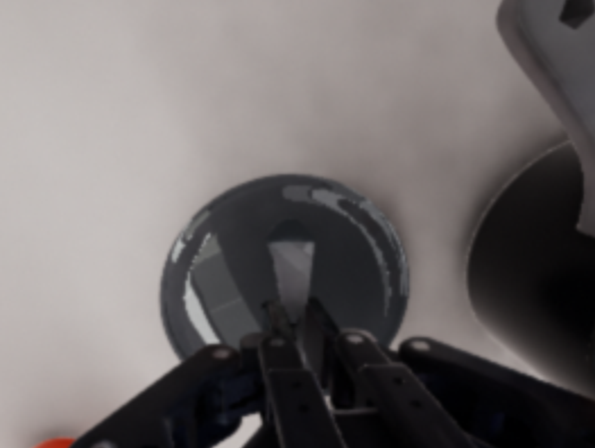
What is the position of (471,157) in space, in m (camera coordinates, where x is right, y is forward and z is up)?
(0.070, 0.200, 0.025)

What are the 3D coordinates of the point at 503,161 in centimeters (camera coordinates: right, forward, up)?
(8.4, 20.4, 2.3)

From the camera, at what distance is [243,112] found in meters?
0.17

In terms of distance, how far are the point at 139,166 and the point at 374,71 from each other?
10.5cm

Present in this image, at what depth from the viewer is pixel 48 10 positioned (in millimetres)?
151

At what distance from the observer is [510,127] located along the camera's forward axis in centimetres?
20.1

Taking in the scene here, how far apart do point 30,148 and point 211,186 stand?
79 millimetres

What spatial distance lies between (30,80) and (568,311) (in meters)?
0.21

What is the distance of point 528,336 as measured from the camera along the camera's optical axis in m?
0.16

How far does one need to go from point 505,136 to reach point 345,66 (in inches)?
3.04

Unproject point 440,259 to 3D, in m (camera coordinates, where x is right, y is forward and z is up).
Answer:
(0.063, 0.207, -0.021)

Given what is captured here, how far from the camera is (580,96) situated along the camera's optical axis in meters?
0.12

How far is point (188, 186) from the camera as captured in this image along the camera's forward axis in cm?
17.4

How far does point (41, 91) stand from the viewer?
0.507ft

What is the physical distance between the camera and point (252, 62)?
172mm

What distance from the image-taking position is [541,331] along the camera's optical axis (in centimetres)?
15.5

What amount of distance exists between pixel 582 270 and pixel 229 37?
0.483 feet
